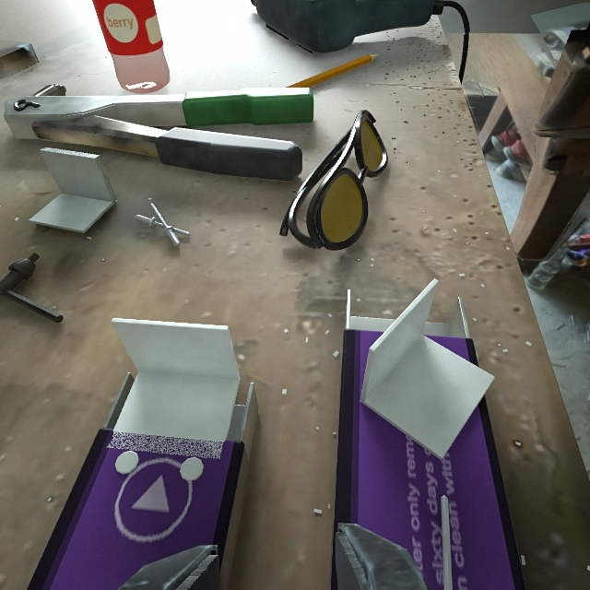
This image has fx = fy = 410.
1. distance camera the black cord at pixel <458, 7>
Somewhere near 20.0 inches.
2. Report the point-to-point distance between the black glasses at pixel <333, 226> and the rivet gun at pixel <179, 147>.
Estimated: 5.4 inches.
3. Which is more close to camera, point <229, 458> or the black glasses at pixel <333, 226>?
Point <229, 458> is nearer.
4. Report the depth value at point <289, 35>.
Approximately 20.0 inches.
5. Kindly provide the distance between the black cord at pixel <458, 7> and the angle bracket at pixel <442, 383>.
I get 21.3 inches.
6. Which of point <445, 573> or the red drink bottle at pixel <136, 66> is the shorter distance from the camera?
It looks like point <445, 573> is nearer.
